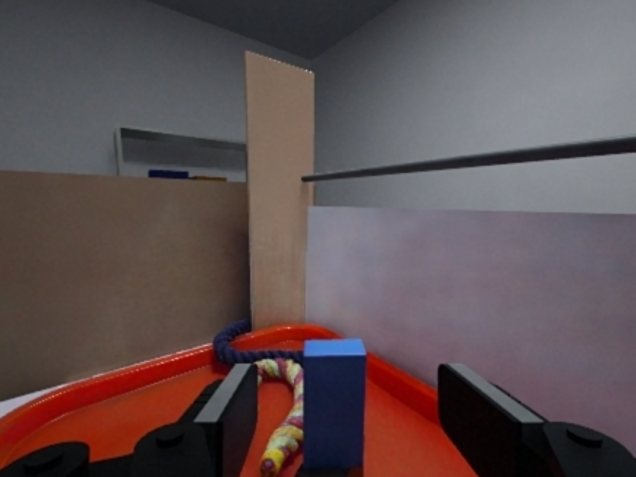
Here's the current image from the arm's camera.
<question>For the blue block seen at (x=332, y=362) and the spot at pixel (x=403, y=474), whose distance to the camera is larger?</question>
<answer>spot at pixel (x=403, y=474)</answer>
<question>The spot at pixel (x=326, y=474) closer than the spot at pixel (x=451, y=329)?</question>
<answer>yes</answer>
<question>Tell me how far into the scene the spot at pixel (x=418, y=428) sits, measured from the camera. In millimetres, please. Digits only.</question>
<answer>218</answer>
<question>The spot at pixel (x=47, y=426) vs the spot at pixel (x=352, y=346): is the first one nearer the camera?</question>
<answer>no</answer>
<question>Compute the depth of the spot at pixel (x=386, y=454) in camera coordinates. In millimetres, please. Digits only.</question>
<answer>194</answer>
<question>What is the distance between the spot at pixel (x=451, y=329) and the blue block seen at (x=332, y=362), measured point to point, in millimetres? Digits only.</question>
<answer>146</answer>
